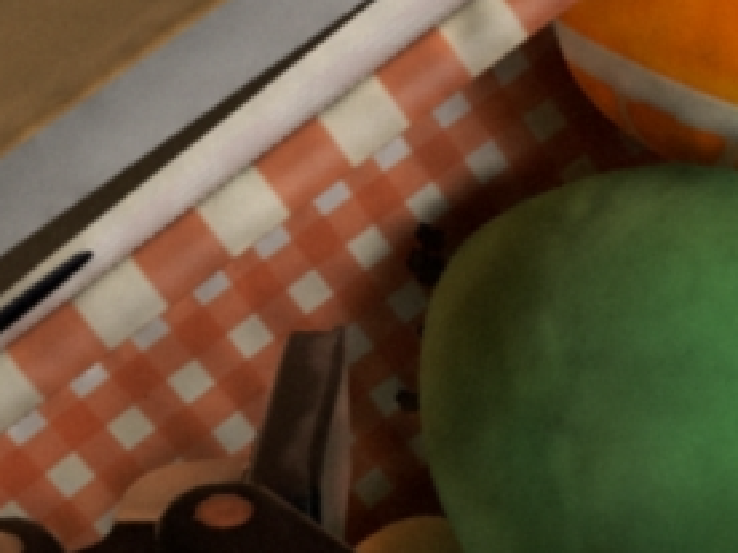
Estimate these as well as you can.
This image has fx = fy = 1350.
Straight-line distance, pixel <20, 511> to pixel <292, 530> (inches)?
3.5 in

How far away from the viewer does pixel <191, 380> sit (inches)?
7.6 in

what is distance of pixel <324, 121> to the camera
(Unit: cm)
9.4 cm

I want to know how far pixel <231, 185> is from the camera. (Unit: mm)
94 mm

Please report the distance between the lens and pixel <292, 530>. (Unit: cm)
11.2 cm

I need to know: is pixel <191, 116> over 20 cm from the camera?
no

